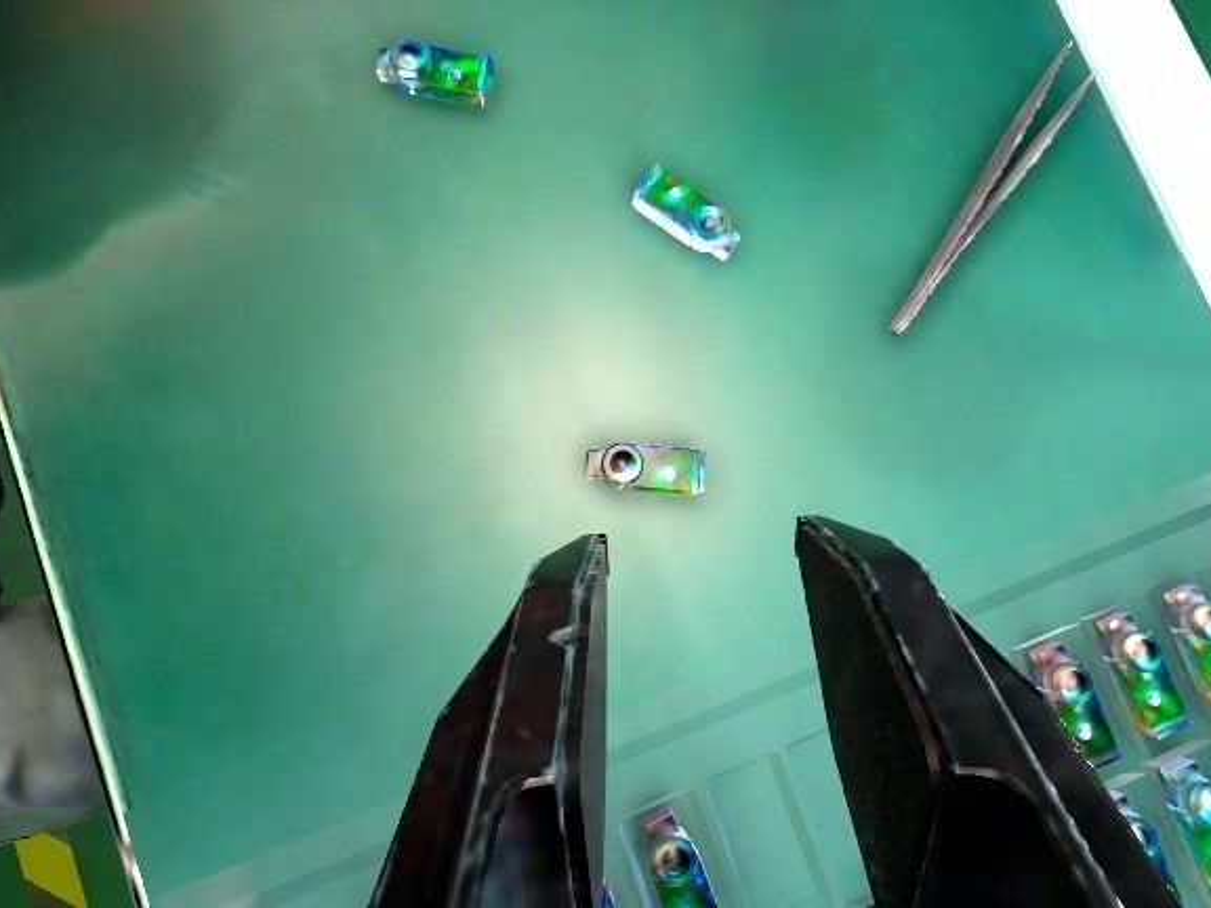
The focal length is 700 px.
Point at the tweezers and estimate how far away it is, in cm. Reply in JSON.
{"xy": [963, 230], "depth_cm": 21.4}
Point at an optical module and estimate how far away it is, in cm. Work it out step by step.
Pixel: (421, 64)
Edges: (378, 59), (491, 84)
Size in pixels = sqrt((491 - 378)^2 + (84 - 59)^2) = 116 px
Real size: about 3.4 cm
Depth = focal length * real size / size in pixels = 700 * 3.4 / 116 = 20.5 cm
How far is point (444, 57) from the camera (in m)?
0.207
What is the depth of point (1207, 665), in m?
0.201
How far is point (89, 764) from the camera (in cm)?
27.1
